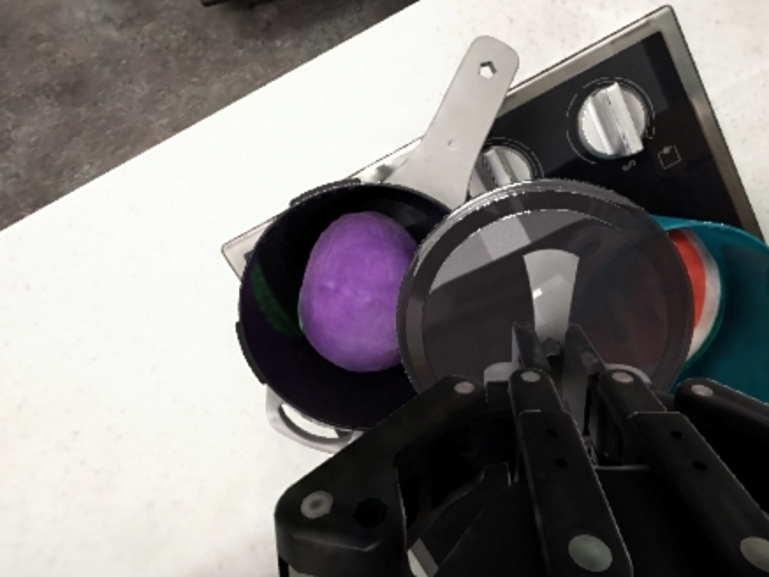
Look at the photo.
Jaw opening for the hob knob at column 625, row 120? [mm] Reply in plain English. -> The estimated width of the hob knob at column 625, row 120 is 41 mm.
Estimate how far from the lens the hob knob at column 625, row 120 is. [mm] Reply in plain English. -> The z-distance from the camera to the hob knob at column 625, row 120 is 255 mm.
